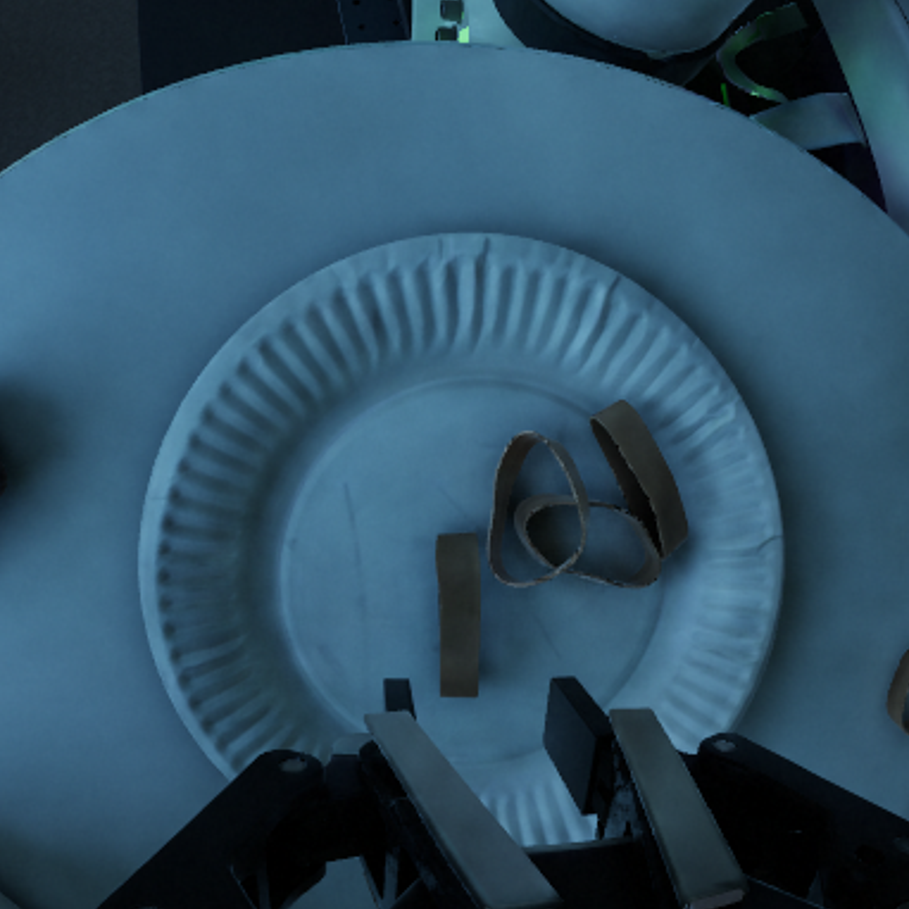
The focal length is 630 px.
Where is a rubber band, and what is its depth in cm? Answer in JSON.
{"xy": [460, 627], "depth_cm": 19.8}
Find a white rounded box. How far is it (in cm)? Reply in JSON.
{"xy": [905, 132], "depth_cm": 19.7}
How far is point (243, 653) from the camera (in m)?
0.210
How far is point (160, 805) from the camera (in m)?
0.231
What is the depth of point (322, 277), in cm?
18.2
